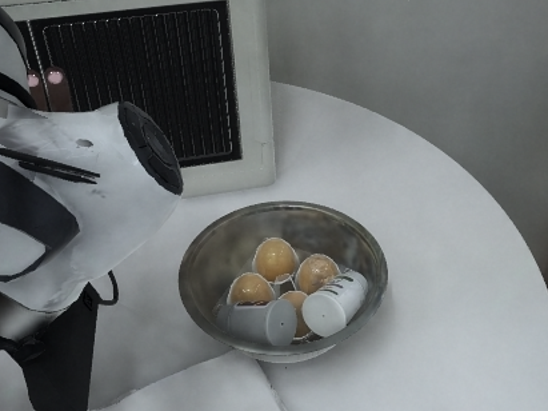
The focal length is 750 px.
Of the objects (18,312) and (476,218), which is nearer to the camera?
(18,312)

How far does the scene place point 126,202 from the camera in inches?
17.96

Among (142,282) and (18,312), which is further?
(142,282)

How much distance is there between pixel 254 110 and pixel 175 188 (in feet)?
1.30

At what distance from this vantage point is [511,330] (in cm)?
74.6

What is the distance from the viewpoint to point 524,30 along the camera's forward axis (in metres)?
1.23

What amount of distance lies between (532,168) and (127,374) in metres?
0.99

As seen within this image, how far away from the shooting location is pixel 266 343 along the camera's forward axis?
664 millimetres

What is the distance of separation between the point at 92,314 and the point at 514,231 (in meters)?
0.49

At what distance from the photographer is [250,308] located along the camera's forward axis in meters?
0.68

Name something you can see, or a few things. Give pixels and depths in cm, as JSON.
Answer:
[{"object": "white toy salt shaker", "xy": [324, 308], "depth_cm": 67.2}]

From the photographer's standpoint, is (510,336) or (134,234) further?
(510,336)

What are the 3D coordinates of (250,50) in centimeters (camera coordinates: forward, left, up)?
(80.6, 2.5, 16.7)

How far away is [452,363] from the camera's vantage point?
0.72m

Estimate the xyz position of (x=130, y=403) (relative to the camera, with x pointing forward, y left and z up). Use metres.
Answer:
(0.672, 0.126, -0.174)

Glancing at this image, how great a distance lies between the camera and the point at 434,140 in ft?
4.43

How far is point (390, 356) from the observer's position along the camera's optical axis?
0.73 m

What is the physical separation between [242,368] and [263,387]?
0.092 ft
